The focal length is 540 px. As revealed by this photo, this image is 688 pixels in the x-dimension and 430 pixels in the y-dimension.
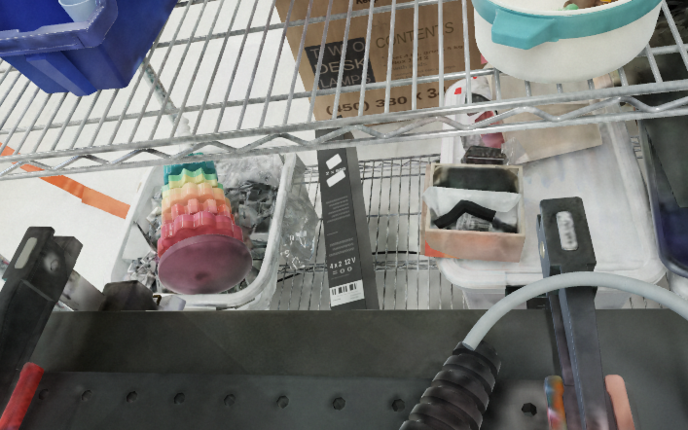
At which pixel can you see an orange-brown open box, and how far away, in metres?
(503,241), 0.748 metres

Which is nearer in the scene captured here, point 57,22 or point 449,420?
point 449,420

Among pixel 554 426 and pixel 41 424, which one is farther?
pixel 41 424

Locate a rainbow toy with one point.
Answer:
[183,275]

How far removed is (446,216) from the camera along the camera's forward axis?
765 millimetres

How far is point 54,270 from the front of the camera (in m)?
0.28

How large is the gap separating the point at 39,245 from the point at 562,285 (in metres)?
0.25

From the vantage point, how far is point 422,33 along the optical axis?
125.4cm

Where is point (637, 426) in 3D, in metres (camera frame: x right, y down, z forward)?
(0.108, 0.078, 0.201)

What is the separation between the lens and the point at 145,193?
1.09 m

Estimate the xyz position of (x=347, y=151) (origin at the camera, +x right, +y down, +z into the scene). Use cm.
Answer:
(0.7, -12.5, 108.4)

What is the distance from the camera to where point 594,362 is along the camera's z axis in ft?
0.63

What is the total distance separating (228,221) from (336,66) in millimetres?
595

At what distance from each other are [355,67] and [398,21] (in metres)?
0.15

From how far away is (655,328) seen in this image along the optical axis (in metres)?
0.23

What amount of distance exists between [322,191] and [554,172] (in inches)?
16.00

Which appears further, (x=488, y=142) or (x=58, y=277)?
(x=488, y=142)

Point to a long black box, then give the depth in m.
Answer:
(348,215), 0.986 m

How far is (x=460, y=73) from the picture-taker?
424 millimetres

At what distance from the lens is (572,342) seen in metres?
0.20
